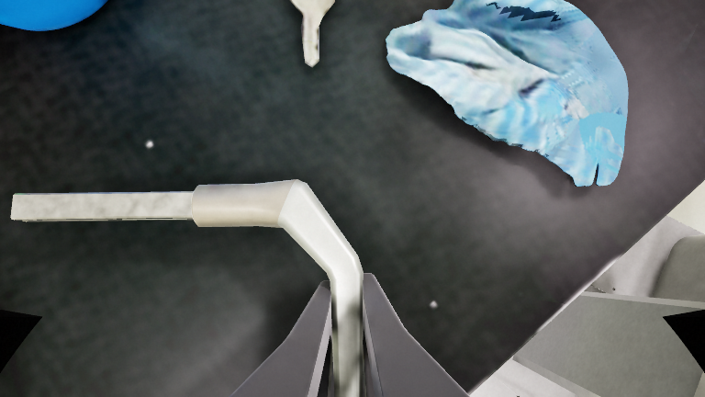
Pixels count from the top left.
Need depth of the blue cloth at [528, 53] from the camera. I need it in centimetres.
16.9 cm
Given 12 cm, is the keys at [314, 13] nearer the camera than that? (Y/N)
N
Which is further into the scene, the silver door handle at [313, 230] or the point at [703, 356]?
the silver door handle at [313, 230]
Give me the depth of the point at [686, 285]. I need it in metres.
0.607 m
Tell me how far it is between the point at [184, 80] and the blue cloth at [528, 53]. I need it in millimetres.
134 mm
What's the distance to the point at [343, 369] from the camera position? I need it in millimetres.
114 mm
